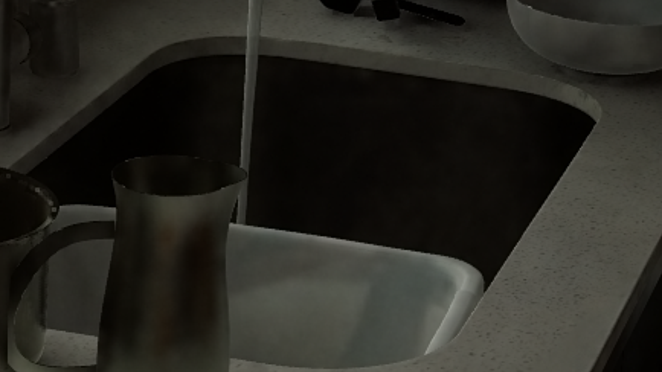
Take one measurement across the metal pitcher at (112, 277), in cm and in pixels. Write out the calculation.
Physical span: about 13.7 cm
Endpoints: (15, 269), (226, 287)
Span in pixels = sqrt((226 - 15)^2 + (287 - 269)^2) = 212 px
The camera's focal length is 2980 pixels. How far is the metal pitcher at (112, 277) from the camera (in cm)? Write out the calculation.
Depth = focal length * physical span / span in pixels = 2980 * 13.7 / 212 = 192.6 cm
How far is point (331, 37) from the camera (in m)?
2.70
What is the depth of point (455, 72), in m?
2.65
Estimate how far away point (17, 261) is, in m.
1.87
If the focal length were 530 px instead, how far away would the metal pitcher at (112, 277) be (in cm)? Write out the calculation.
Depth = focal length * physical span / span in pixels = 530 * 13.7 / 212 = 34.2 cm
